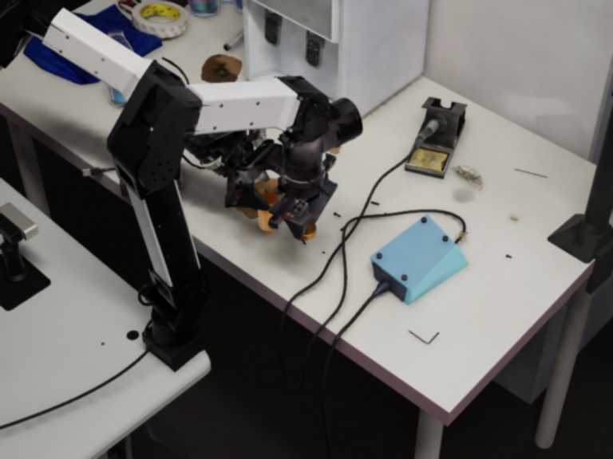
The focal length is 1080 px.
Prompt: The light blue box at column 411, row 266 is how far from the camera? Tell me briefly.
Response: 169 centimetres from the camera.

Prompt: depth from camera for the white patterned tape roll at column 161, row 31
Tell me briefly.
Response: About 217 centimetres from the camera.

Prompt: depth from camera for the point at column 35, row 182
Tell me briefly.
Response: Depth: 232 centimetres.

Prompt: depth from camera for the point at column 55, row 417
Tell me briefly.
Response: About 153 centimetres.

